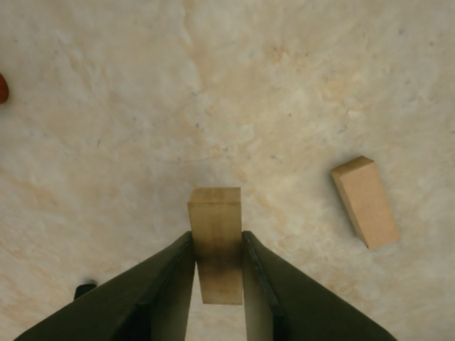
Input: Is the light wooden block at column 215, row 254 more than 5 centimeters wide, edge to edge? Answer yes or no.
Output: No.
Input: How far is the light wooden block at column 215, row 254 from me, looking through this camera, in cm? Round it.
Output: 10 centimeters.
